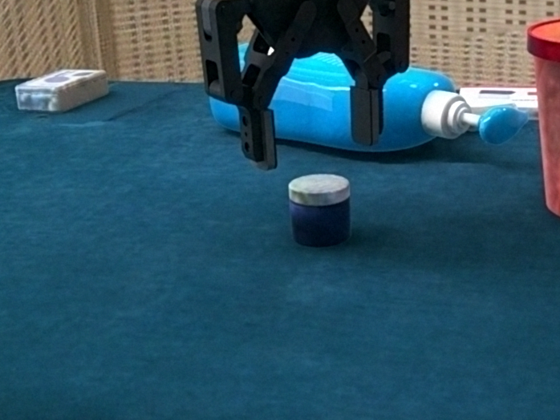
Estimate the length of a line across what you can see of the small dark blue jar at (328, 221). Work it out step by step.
True size ~ 3.8 cm
Edge pixels: (291, 224), (351, 220)
Apparent size = sqrt((351 - 291)**2 + (224 - 220)**2) = 60 px
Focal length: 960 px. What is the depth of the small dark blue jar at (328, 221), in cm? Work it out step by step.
Depth = focal length * true size / apparent size = 960 * 3.8 / 60 = 60.8 cm
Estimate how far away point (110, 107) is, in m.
0.979
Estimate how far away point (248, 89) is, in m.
0.559
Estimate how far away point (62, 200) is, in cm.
71.1
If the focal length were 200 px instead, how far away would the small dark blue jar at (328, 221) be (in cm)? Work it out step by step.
Depth = focal length * true size / apparent size = 200 * 3.8 / 60 = 12.7 cm
